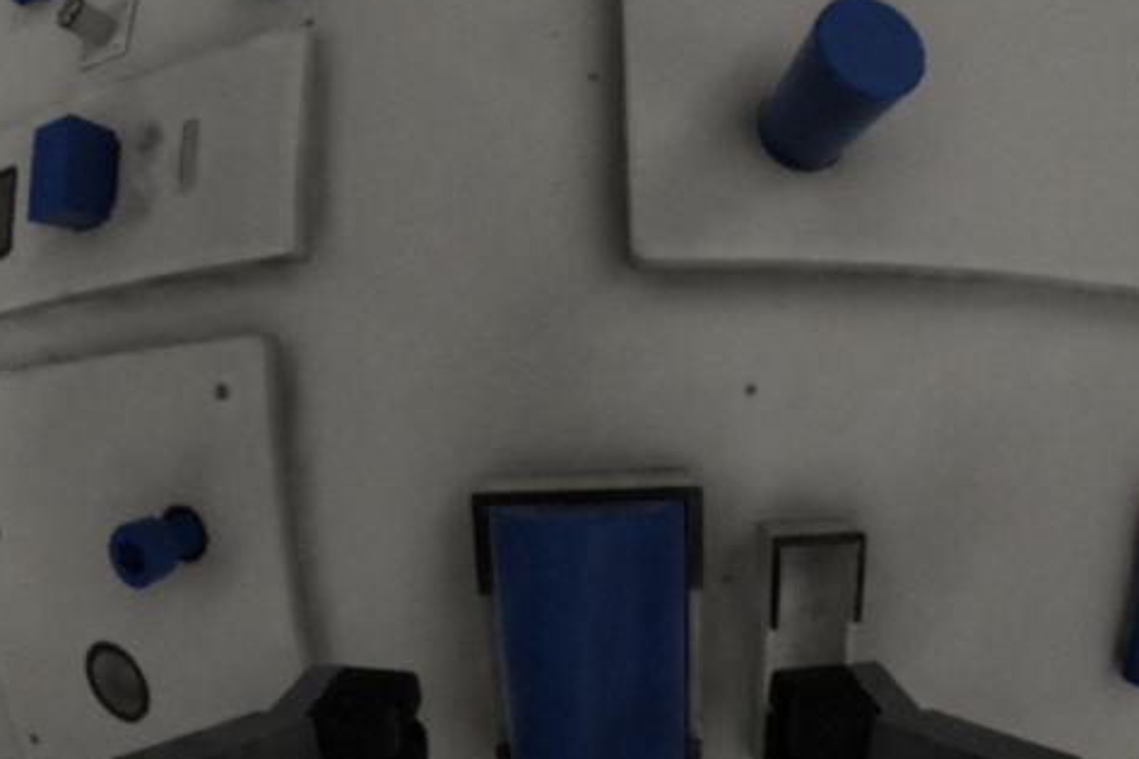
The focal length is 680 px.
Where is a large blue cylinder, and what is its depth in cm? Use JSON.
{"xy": [600, 596], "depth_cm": 10.0}
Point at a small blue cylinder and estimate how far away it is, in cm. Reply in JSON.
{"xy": [152, 543], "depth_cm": 10.4}
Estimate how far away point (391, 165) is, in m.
0.121
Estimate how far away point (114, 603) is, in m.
0.124
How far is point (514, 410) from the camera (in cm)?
12.9
